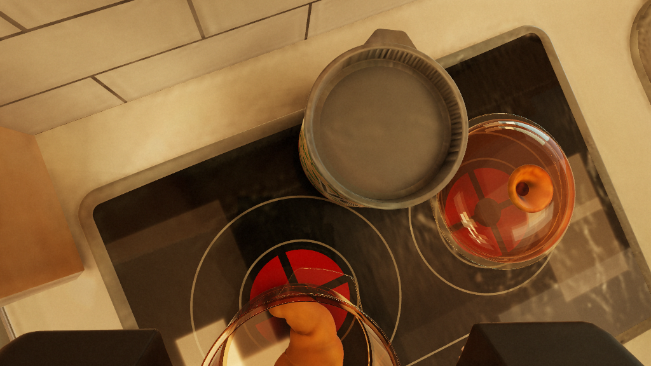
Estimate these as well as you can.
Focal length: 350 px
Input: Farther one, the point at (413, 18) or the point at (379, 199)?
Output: point at (413, 18)
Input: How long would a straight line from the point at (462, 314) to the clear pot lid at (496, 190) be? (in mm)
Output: 70
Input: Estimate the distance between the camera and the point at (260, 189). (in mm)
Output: 181
